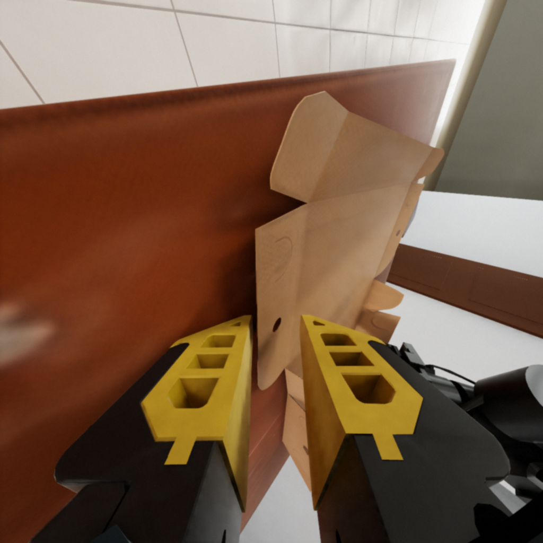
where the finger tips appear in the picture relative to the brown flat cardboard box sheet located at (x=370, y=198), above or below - below
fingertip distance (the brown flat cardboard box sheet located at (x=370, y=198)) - 4.4 inches
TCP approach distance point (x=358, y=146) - 1.2 inches
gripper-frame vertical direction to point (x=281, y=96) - up
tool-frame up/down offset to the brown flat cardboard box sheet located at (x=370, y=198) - up by 1.9 inches
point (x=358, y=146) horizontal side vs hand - right
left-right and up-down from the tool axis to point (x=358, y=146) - right by 1.4 inches, up by 3.0 inches
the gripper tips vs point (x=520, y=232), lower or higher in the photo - lower
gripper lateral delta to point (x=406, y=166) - right by 4.3 inches
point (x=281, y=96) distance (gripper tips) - 3.6 inches
